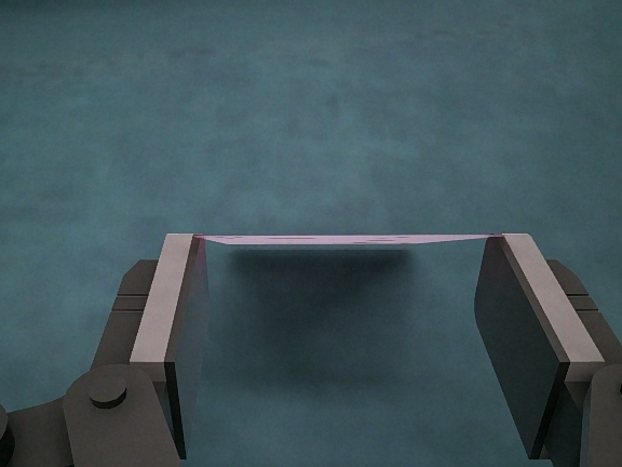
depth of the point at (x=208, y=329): 19 cm
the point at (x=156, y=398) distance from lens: 9 cm
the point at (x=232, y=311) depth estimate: 19 cm
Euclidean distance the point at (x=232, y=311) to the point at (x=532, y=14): 17 cm
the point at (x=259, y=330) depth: 19 cm
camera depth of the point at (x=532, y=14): 26 cm
